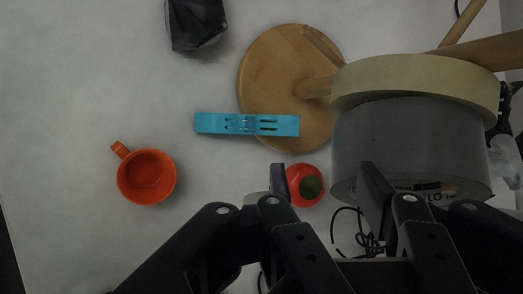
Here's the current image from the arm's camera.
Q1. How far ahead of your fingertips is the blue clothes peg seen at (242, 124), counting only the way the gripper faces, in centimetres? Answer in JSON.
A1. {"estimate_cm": 21.1}

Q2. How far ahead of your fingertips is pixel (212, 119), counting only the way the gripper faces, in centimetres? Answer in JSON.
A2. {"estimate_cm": 21.0}

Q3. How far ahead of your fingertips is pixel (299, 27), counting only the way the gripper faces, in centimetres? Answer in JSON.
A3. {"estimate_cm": 29.9}

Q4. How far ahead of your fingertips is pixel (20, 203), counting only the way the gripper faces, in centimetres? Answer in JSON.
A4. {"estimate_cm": 14.2}

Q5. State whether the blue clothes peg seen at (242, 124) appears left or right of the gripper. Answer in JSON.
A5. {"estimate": "left"}

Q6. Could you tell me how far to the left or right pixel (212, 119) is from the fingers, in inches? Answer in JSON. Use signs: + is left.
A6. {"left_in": 3.3}

